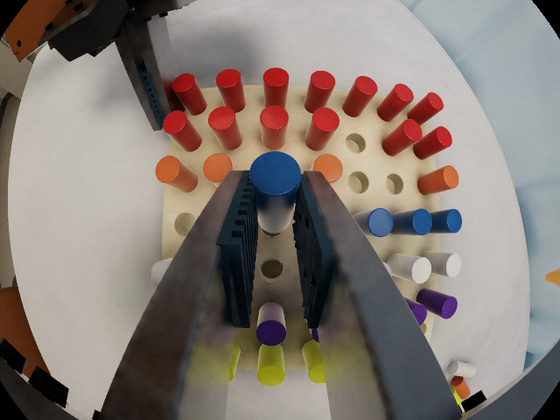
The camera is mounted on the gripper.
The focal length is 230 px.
Operator: Which has the larger depth value, the loose white peg at [453, 369] or the blue peg at [274, 189]?
Robot: the loose white peg
Operator: How far back from the lens is the purple peg at [266, 332] (cm)? Round it.
Robot: 10cm
Operator: How far back from the lens is the yellow peg at [265, 373] (cm)? Round it.
Robot: 9cm
Operator: Tell me if the surface at [390, 244] is farther away than the red peg at [363, 83]. Answer yes or no.
Robot: yes
Operator: how far the red peg at [363, 83] from the yellow peg at [265, 373]
[cm] Round it.
Robot: 17cm
Operator: Estimate the distance from the camera to the surface at [195, 193]. [cm] Round it.
Robot: 13cm
